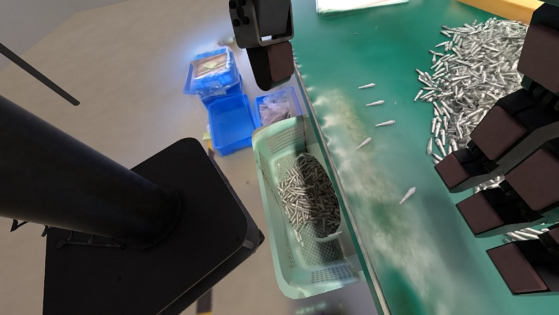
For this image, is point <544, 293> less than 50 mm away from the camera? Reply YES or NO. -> NO.
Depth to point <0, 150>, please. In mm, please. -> About 266 mm.
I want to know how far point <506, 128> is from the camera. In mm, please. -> About 116 mm.
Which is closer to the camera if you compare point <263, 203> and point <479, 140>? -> Point <479, 140>.
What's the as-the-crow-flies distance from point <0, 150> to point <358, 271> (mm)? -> About 522 mm.
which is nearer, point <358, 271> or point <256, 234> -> Point <358, 271>.
